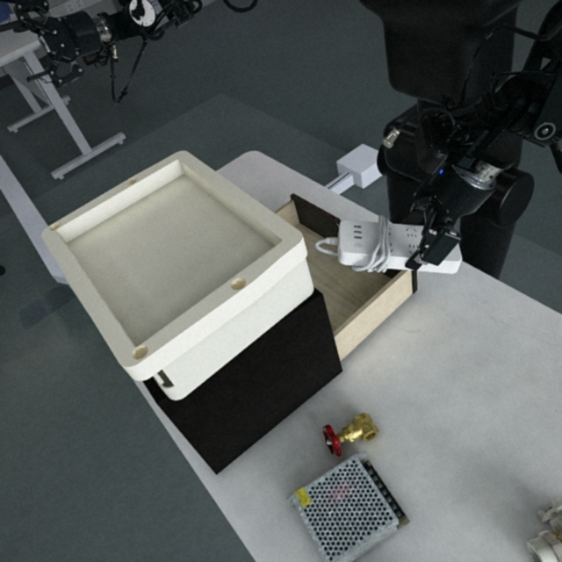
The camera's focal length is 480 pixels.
Along the viewing direction, how far away is the silver metal power supply at x=353, y=498 in centimetres? Tell me briefly.
Answer:
Roughly 64.2 cm.
Less than 30 cm between the lens and the cream rectangular container at x=202, y=255? Write 1 for yes and 0 for no.
Answer:
0
Let me know the depth of the white power strip at x=399, y=243. (Unit: centimetres) Tell me briefly.
Answer:
74.9 cm, roughly.
Would you say the brass valve at x=362, y=430 sits under 50 cm away from the camera? Write 1 for yes and 0 for no.
Answer:
0
depth of pixel x=484, y=9
(Unit: centimetres) Tell me briefly.
Answer:
73.1 cm.
How far does the brass valve at x=362, y=430 sit from the white power strip at x=399, y=243 in centimetres? Tell me briefly.
Answer:
I get 28.8 cm.
